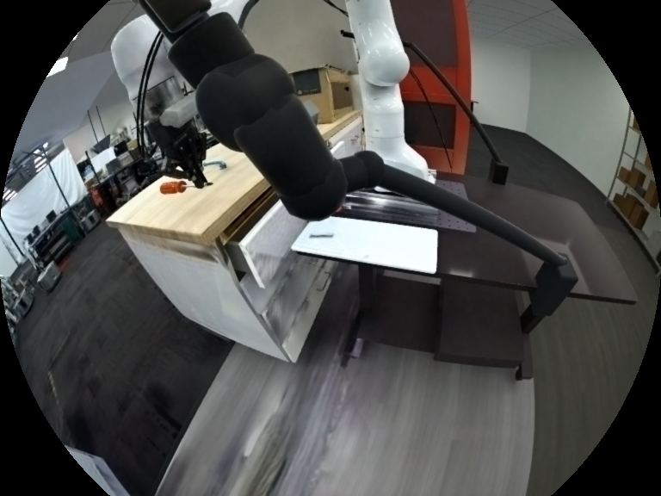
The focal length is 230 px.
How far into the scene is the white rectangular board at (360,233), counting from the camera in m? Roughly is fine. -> Approx. 0.56 m
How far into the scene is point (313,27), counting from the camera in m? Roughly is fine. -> Approx. 1.15 m
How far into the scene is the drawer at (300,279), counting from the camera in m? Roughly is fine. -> Approx. 0.89 m
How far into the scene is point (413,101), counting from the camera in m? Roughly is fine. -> Approx. 1.45 m
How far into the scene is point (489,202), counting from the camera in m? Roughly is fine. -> Approx. 0.62 m
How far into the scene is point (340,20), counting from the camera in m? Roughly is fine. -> Approx. 1.07 m
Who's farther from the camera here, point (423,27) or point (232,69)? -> Point (423,27)
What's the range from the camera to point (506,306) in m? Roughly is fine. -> Approx. 0.85 m
